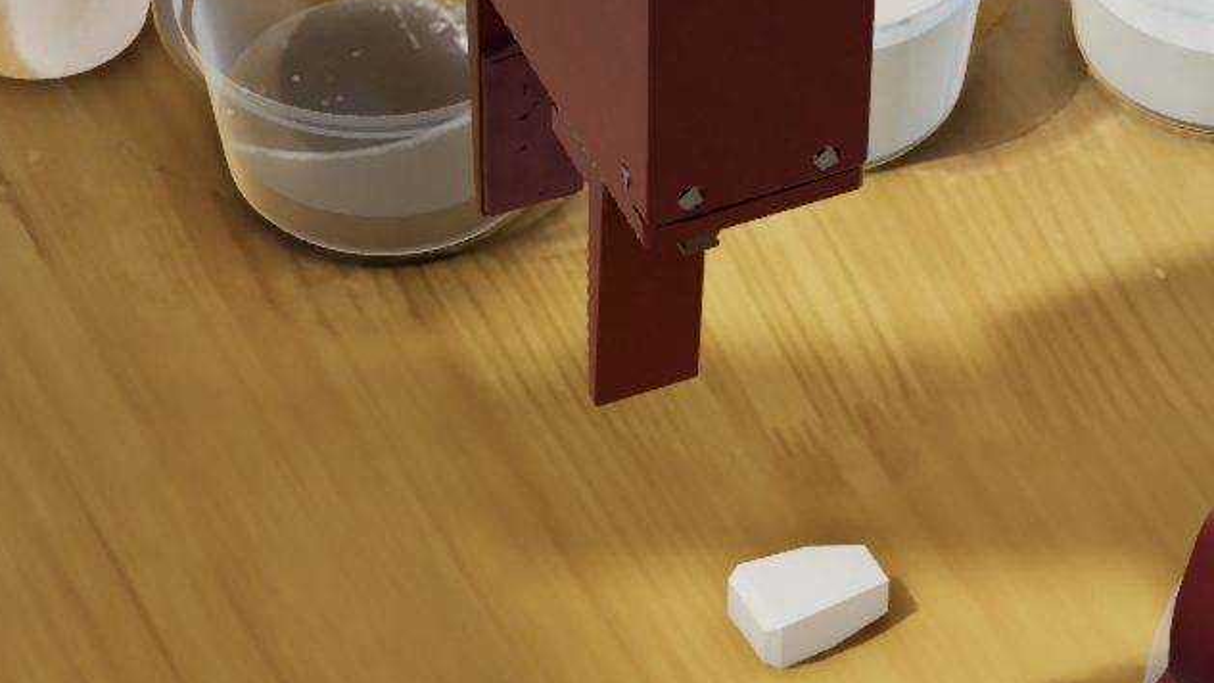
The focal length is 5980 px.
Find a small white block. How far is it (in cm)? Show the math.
Location: (833, 593)
Edges: (736, 627), (878, 566)
Apparent size = sqrt((878 - 736)^2 + (627 - 566)^2) = 155 px
True size: about 3.4 cm
Depth = focal length * true size / apparent size = 5980 * 3.4 / 155 = 131.2 cm
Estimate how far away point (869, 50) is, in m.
1.063
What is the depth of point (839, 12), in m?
1.053
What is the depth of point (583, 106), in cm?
108.7
